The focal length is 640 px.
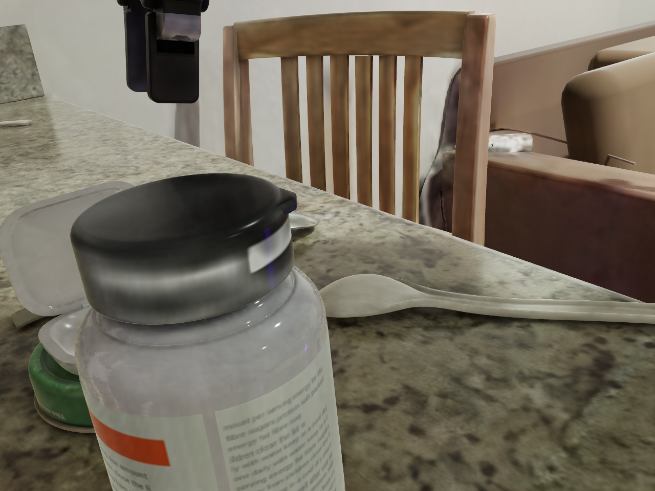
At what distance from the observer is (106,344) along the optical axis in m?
0.113

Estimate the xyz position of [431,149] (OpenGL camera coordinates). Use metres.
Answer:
(0.254, 0.235, -1.561)

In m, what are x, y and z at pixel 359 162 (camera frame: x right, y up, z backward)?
(0.051, 0.133, -1.020)

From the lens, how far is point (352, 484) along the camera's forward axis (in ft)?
0.633

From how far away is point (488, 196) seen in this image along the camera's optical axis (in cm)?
140.0

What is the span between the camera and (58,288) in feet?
0.826

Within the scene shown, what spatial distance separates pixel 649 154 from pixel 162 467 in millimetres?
1489

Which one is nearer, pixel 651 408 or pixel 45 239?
pixel 651 408

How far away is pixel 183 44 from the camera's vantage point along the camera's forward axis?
0.284 meters

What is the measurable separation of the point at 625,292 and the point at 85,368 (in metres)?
1.249

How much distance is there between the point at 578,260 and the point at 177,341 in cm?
127.0

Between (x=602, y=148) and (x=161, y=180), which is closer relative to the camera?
(x=161, y=180)

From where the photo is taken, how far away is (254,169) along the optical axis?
0.512m

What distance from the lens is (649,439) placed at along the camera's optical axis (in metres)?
0.199

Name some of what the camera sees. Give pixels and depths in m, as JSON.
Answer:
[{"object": "spoon", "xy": [350, 297], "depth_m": 0.277}, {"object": "wooden chair", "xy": [414, 38], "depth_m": 0.893}]

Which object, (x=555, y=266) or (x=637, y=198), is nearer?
(x=637, y=198)

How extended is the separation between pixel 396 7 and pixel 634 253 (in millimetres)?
703

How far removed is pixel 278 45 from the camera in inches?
40.67
